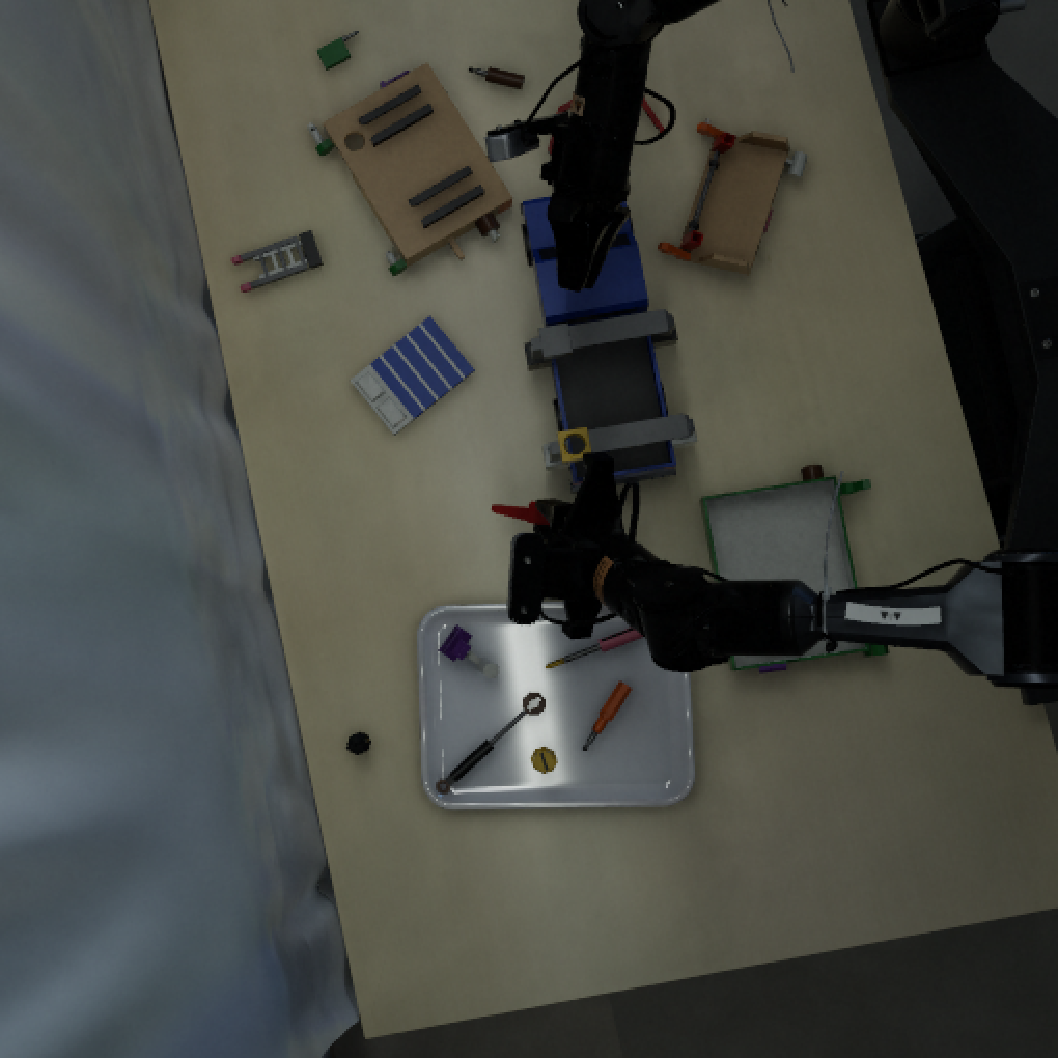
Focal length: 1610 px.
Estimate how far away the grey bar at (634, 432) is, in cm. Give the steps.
True span ≈ 13.5 cm
Endpoints: (548, 450), (692, 421)
Span in the image = sqrt((692 - 548)^2 + (450 - 421)^2) = 147 px
Distance from the camera = focal length * true span / span in the image = 1610 * 13.5 / 147 = 147.9 cm
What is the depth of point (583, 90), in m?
1.323
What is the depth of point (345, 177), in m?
1.664
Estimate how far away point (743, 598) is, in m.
1.196
